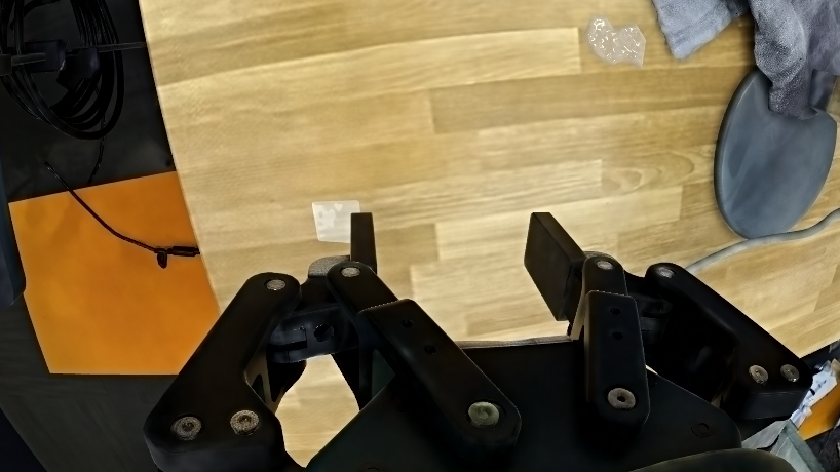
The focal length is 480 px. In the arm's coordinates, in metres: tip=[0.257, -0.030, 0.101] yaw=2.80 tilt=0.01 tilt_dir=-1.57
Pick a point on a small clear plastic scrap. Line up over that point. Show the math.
Small clear plastic scrap: at (631, 36)
Spot straight below the gripper: (416, 148)
Offset right in the picture ≈ 0.128 m
Offset up in the picture ≈ 0.072 m
Picture right, in the arm's axes = (cos(yaw), sin(yaw)) = (cos(2.80), sin(2.80)) = (-0.942, 0.335)
Picture up, in the arm's axes = (-sin(yaw), cos(yaw)) = (-0.335, -0.942)
Move = offset right * picture right + offset up * picture up = 0.128 * (-0.942, 0.335) + 0.072 * (-0.335, -0.942) = (-0.145, -0.025) m
Target = tip + move = (0.257, -0.030) + (-0.145, -0.025) = (0.112, -0.055) m
Length of the move = sqrt((-0.145)^2 + (-0.025)^2) = 0.147 m
Lined up to begin with (within 0.02 m)? 0.147 >= 0.02, so no
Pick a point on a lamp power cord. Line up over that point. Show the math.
Lamp power cord: at (777, 236)
Spot straight below the gripper: (416, 148)
Offset right in the picture ≈ 0.255 m
Offset up in the picture ≈ -0.041 m
Picture right, in the arm's axes = (cos(yaw), sin(yaw)) = (cos(2.80), sin(2.80)) = (-0.942, 0.335)
Picture up, in the arm's axes = (-sin(yaw), cos(yaw)) = (-0.335, -0.942)
Move = offset right * picture right + offset up * picture up = 0.255 * (-0.942, 0.335) + (-0.041) * (-0.335, -0.942) = (-0.226, 0.124) m
Target = tip + move = (0.257, -0.030) + (-0.226, 0.124) = (0.031, 0.094) m
Length of the move = sqrt((-0.226)^2 + 0.124^2) = 0.258 m
Lined up to begin with (within 0.02 m)? 0.258 >= 0.02, so no
